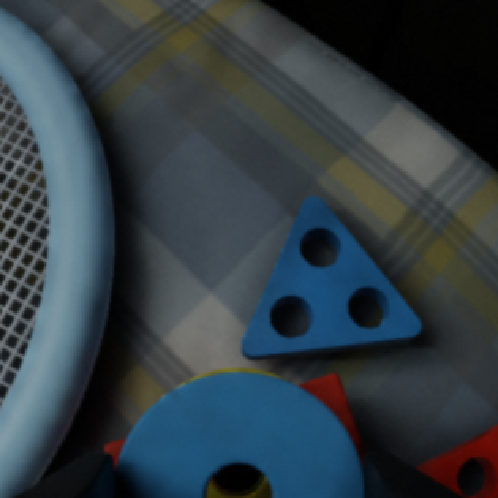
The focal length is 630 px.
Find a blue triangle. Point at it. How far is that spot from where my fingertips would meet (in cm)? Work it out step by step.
Where the fingertips would meet: at (230, 482), depth ≈ 10.5 cm
Blue triangle: at (298, 282), depth ≈ 17.5 cm
Forward = object depth − fingertip depth = 17.5 − 10.5 = 7.0 cm
Right of the fingertips ≈ 1.8 cm
Down from the fingertips ≈ -3.3 cm
Total distance = √(forward² + right² + down²) = √(7.0² + 1.8² + (-3.3)²) = 7.9 cm
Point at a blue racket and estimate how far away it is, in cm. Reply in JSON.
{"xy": [68, 359], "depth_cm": 16.0}
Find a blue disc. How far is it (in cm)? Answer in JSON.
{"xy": [223, 415], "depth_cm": 10.6}
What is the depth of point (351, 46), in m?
0.81
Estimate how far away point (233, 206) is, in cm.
19.1
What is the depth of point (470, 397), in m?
0.17
